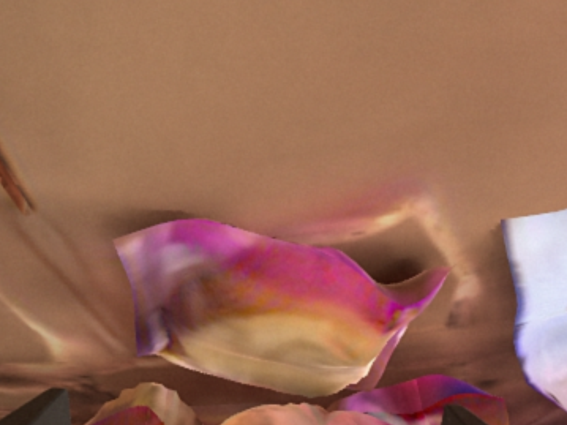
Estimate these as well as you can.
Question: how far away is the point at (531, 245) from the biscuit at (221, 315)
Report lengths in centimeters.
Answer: 6 centimeters

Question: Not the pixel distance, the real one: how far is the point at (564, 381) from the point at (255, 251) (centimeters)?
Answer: 7 centimeters

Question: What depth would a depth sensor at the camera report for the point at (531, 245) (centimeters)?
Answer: 11 centimeters

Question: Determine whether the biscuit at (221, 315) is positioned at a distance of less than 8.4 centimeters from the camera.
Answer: no

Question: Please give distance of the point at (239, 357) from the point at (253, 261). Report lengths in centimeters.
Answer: 3 centimeters

